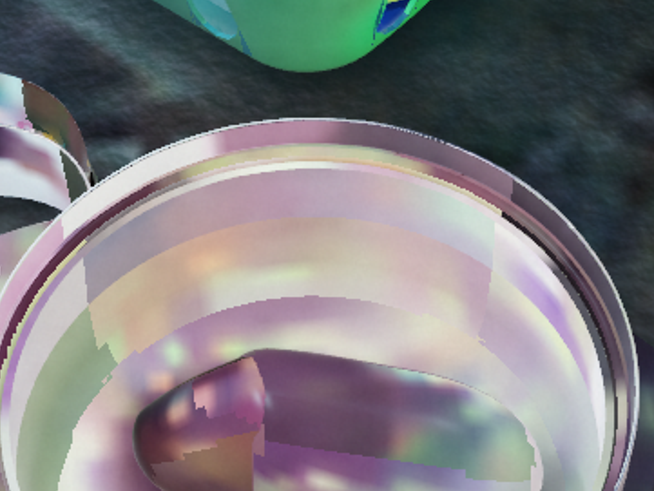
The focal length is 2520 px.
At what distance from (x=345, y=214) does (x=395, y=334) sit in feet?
0.104

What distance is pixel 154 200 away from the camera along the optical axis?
48.3cm

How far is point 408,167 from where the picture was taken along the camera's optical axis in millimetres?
485

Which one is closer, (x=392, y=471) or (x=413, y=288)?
(x=392, y=471)

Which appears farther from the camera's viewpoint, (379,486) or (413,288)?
(413,288)

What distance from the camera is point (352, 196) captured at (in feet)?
1.624

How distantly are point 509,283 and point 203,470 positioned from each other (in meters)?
0.070

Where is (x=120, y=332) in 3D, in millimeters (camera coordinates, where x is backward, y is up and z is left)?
(-508, -17, 41)

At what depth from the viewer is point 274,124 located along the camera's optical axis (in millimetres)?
481

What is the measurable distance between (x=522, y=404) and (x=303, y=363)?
55mm

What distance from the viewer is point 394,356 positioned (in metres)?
0.516

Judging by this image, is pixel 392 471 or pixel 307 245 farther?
pixel 307 245

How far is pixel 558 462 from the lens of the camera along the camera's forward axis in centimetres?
49.9

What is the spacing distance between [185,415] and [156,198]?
4.2cm

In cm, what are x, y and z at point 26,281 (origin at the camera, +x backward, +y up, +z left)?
(-47.0, -0.7, 5.6)

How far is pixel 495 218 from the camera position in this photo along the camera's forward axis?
481mm

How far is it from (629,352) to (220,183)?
3.43 inches

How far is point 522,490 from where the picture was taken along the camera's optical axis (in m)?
0.474

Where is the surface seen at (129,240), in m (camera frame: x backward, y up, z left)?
(-0.486, 0.001, 0.038)

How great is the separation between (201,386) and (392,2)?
0.126 m

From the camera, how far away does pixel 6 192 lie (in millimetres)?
543
